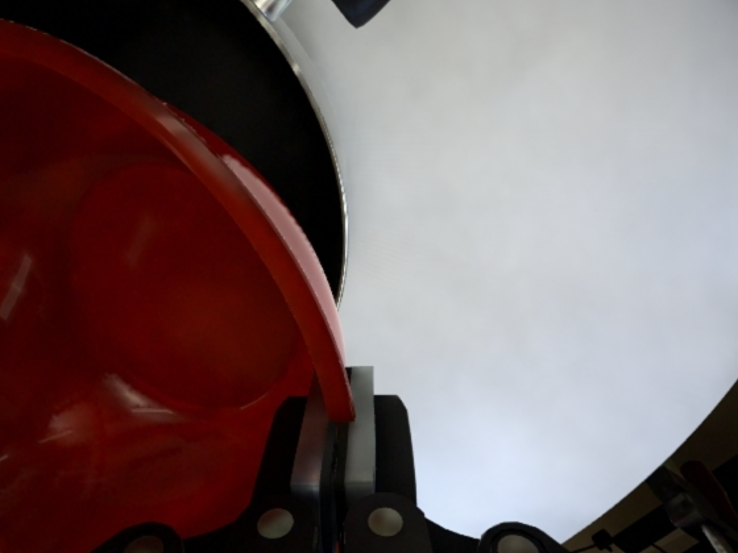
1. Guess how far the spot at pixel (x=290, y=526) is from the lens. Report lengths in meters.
Roughly 0.079 m from the viewpoint.
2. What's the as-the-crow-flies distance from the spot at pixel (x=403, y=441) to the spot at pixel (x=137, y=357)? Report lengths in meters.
Straight line: 0.125 m.
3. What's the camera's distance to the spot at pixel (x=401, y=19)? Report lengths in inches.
Estimated at 10.7 in.
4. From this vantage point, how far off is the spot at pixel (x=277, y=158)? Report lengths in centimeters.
Somewhere near 29.8 cm.
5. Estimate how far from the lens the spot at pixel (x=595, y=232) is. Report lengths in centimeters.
Maybe 32.3 cm.
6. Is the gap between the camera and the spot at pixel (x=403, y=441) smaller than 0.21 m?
Yes.
